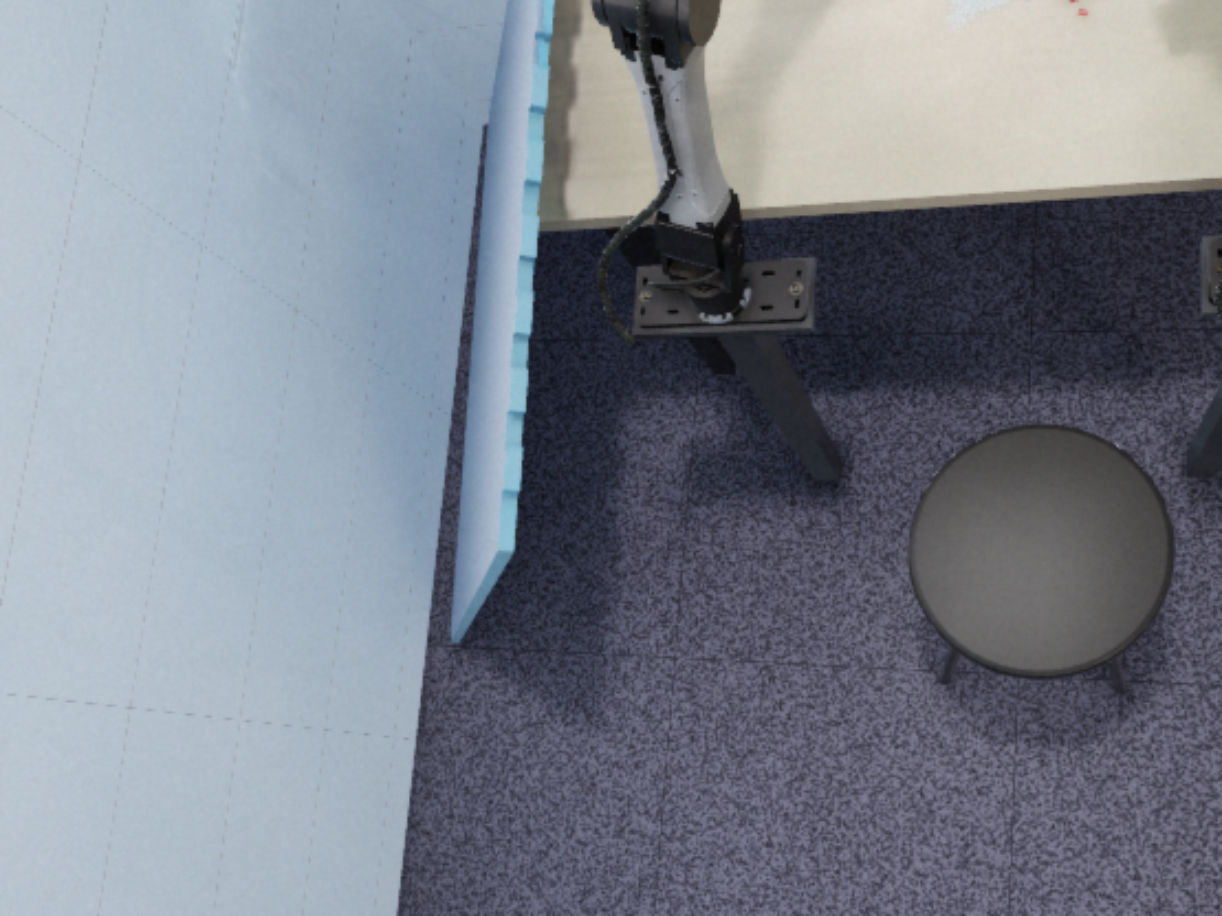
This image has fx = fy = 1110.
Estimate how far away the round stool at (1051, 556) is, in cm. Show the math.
Real size ~ 33.7 cm
Edge pixels: (907, 549), (1175, 563)
Apparent size = sqrt((1175 - 907)**2 + (563 - 549)**2) = 268 px
Depth = focal length * real size / apparent size = 1110 * 33.7 / 268 = 139.6 cm
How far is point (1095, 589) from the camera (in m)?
1.414
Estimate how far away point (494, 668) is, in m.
2.066
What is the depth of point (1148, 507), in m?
1.416
